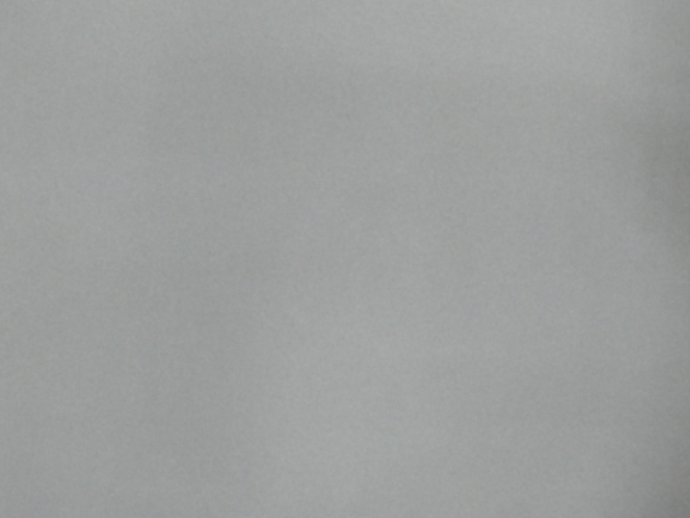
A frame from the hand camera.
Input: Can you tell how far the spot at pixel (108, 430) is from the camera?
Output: About 0.086 m
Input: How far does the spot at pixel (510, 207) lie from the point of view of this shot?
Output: About 0.079 m
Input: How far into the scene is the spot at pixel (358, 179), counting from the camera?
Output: About 0.079 m
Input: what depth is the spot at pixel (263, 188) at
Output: About 0.080 m
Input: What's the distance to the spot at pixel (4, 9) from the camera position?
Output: About 0.078 m
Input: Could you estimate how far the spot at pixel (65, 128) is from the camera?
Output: About 0.080 m
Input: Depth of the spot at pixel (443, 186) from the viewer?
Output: About 0.079 m
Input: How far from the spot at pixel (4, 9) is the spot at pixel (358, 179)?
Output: About 0.019 m
